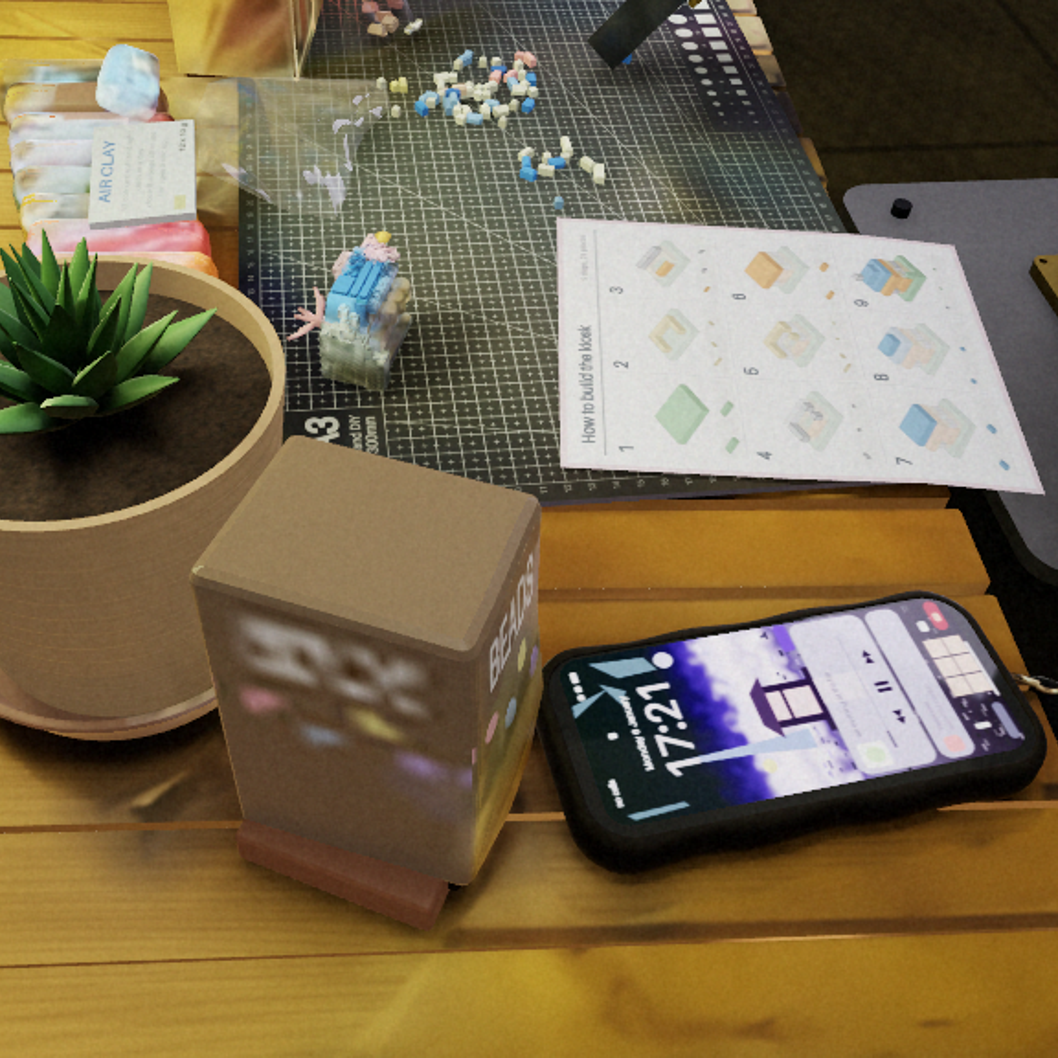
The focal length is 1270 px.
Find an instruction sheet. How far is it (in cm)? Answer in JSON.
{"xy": [829, 327], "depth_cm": 58.1}
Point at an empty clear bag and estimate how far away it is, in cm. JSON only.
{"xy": [265, 140], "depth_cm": 62.7}
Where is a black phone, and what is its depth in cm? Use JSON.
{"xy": [621, 733], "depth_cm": 41.7}
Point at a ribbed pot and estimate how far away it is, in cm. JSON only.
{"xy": [68, 430], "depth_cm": 38.0}
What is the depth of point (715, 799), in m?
0.40
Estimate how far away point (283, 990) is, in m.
0.37
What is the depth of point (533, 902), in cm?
39.3
